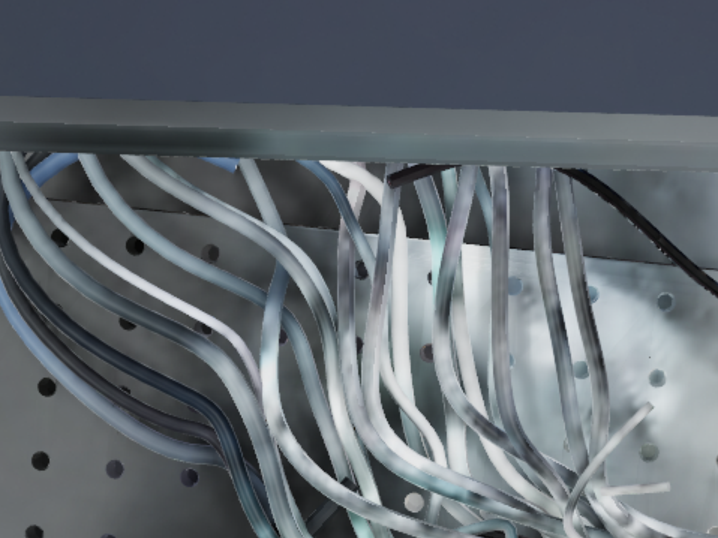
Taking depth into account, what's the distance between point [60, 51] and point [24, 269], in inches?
The distance from point [60, 51] to point [24, 269] is 11.9 in.

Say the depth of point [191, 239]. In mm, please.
Relative to the camera, point [191, 239] sits at a depth of 554 mm.

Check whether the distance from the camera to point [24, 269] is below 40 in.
yes

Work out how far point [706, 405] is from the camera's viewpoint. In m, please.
The estimated depth of point [706, 405] from the camera is 0.534 m.

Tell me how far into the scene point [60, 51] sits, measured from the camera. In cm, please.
From the viewpoint of this photo, point [60, 51] is 25.1 cm away.

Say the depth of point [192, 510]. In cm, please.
Point [192, 510] lies at roughly 55.6 cm from the camera.

